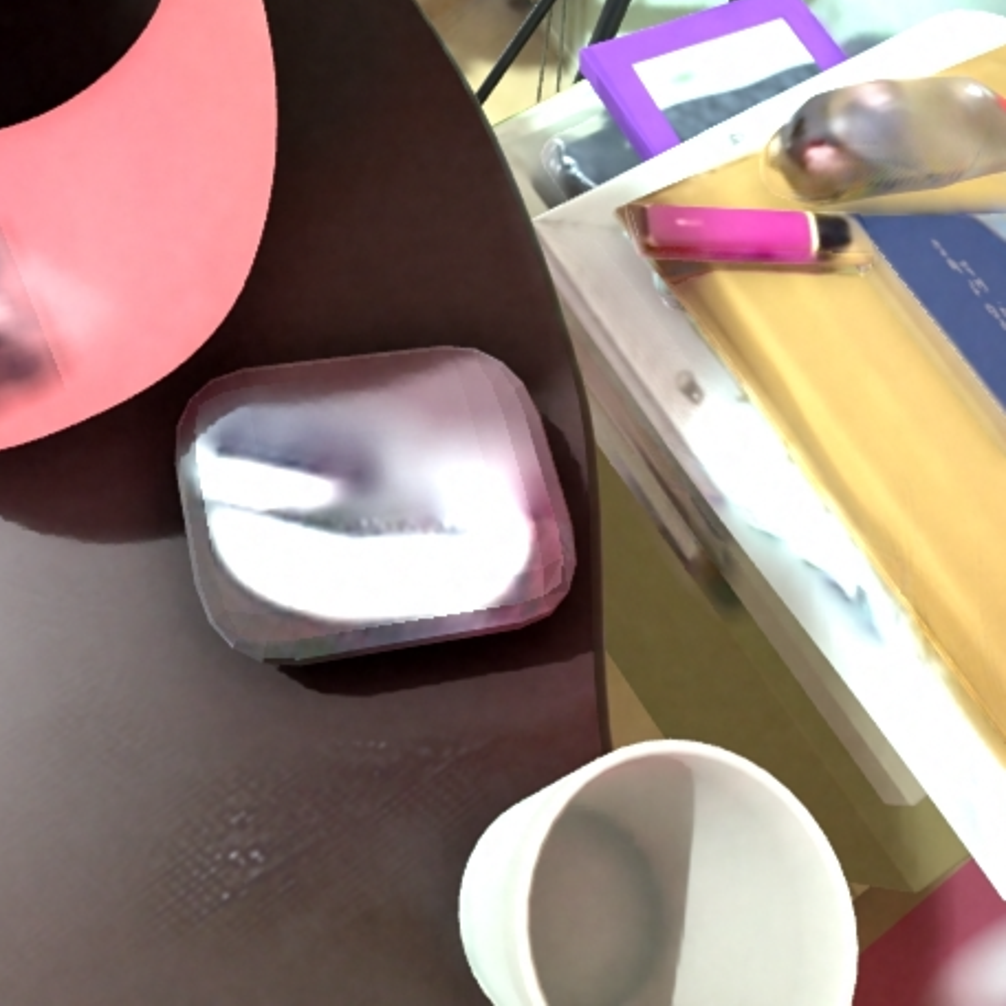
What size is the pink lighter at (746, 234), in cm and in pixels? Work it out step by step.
Physical size ~ 13.6 cm
Edge pixels: (629, 230), (871, 240)
Size in pixels = sqrt((871 - 629)**2 + (240 - 230)**2) = 242 px
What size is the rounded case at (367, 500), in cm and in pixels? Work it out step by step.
Physical size ~ 6.1 cm
Edge pixels: (187, 531), (556, 469)
Size in pixels = sqrt((556 - 187)**2 + (531 - 469)**2) = 374 px
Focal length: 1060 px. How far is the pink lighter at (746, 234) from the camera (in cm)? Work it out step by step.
Distance from the camera = focal length * physical size / size in pixels = 1060 * 13.6 / 242 = 59.6 cm
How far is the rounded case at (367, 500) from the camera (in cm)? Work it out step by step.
Distance from the camera = focal length * physical size / size in pixels = 1060 * 6.1 / 374 = 17.3 cm
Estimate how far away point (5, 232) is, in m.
0.137
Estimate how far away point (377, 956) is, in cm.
16.2
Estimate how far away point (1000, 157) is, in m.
0.564
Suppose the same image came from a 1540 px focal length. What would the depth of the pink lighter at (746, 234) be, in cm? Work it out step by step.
Distance from the camera = focal length * physical size / size in pixels = 1540 * 13.6 / 242 = 86.5 cm
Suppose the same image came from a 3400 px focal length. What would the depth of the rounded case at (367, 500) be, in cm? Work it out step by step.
Distance from the camera = focal length * physical size / size in pixels = 3400 * 6.1 / 374 = 55.5 cm
